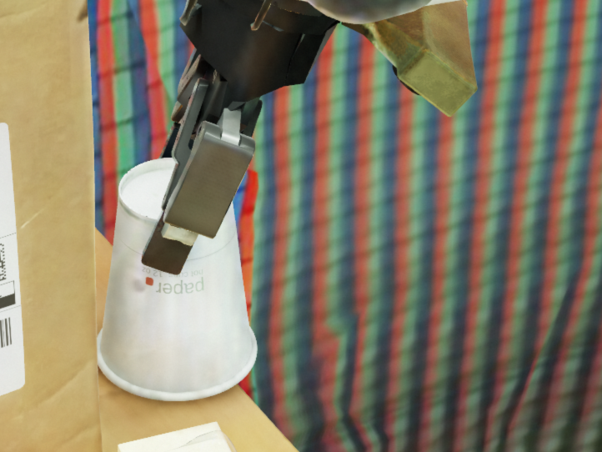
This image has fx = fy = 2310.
Depth of the spot at pixel x=27, y=144 from the viewer? Answer in centimeters. Answer in JSON.

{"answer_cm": 103.1}

Depth of the spot at pixel x=6, y=27 from the viewer? Answer in centimeters. Answer in JSON.

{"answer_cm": 99.3}

Depth of the spot at pixel x=294, y=49 from the viewer? Answer in centimeters. Answer in JSON.

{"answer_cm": 112.1}

Depth of the spot at pixel x=102, y=266 from the viewer? Answer in centimeters. Answer in JSON.

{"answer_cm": 132.9}

Depth of the spot at pixel x=32, y=265 from the viewer? Answer in centimeters. Answer in JSON.

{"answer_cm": 106.8}

Depth of the spot at pixel x=164, y=412 from the viewer? Answer in centimeters. Answer in JSON.

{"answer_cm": 122.3}

is the spot at pixel x=248, y=438 closer than 190 cm to the camera
Answer in JSON.

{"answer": true}

